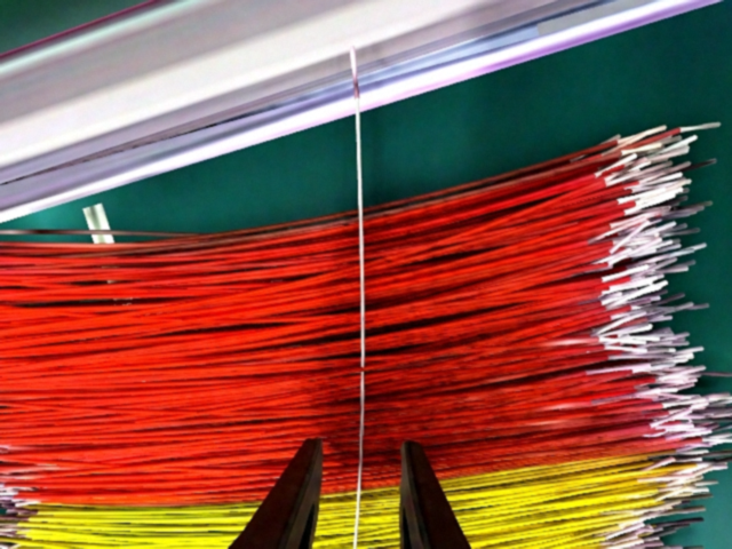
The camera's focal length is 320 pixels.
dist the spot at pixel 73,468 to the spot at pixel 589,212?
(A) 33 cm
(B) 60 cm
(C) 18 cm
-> C
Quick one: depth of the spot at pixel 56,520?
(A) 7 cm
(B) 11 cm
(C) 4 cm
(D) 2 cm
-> B
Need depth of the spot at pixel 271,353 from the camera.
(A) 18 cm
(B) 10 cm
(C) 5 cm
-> B
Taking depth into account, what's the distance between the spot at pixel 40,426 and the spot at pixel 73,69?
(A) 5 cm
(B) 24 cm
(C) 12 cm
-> C
